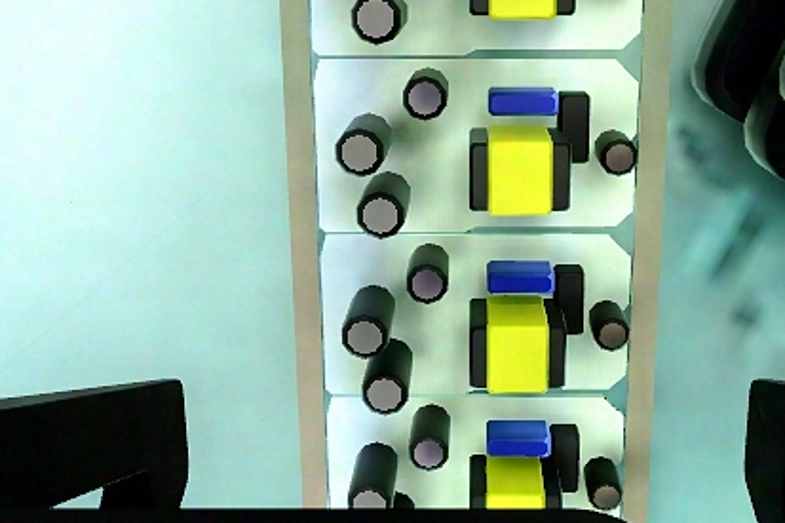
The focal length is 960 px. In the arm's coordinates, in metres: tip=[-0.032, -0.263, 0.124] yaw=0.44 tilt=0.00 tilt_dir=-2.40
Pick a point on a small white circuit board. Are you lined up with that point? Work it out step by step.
Small white circuit board: pixel (375, 326)
Spot straight below the gripper: (467, 312)
Error right in the image ≈ -0.015 m
Error up in the image ≈ 0.003 m
Image right, in the arm's axes = (cos(yaw), sin(yaw)) = (cos(0.44), sin(0.44)) = (0.905, 0.426)
Image up, in the arm's axes = (-sin(yaw), cos(yaw)) = (-0.426, 0.905)
Move = error right × image right + error up × image up = -0.015 × (0.905, 0.426) + 0.003 × (-0.426, 0.905) = (-0.015, -0.004) m
New position = tip + move = (-0.032, -0.263) + (-0.015, -0.004) = (-0.047, -0.267) m
Distance to move = √((-0.015)² + (-0.004)²) = 0.016 m
Lined up (within 0.02 m)? 0.016 < 0.02, so yes
